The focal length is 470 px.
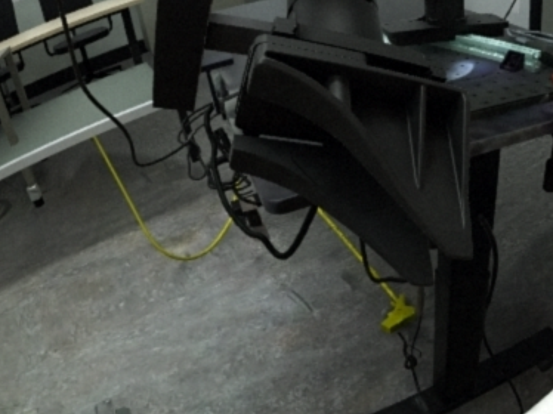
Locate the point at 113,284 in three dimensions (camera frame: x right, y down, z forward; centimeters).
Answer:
(-59.0, 26.5, 160.1)

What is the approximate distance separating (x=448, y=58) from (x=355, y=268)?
876 millimetres

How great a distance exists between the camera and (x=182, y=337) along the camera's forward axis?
52.22 inches

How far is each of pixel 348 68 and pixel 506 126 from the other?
350mm

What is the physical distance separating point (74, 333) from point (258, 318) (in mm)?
641

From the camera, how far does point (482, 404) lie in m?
0.932

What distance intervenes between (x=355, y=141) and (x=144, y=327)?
4.403ft

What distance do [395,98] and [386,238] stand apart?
0.224 feet

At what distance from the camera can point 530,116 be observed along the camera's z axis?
47.6 cm

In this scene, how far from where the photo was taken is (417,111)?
20.0cm

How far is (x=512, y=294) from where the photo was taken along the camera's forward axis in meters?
1.173

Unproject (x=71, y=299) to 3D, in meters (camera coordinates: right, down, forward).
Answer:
(-0.754, 0.317, 1.583)

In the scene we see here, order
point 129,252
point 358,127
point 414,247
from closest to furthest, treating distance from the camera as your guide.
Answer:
point 358,127
point 414,247
point 129,252

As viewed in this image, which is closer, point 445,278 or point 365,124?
point 365,124

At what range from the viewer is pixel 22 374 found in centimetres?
132.4

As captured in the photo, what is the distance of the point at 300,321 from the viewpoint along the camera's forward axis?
1282 mm

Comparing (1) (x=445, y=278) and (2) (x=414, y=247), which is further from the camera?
(1) (x=445, y=278)

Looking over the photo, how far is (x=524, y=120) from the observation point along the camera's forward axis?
469 millimetres

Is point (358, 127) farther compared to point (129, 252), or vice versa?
point (129, 252)

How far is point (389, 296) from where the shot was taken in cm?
128.4

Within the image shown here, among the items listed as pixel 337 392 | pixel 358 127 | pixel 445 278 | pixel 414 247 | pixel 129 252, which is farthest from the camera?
pixel 129 252

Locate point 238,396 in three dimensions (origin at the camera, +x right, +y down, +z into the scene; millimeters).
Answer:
(-109, 472, 1117)

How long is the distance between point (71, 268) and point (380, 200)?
1.754 meters
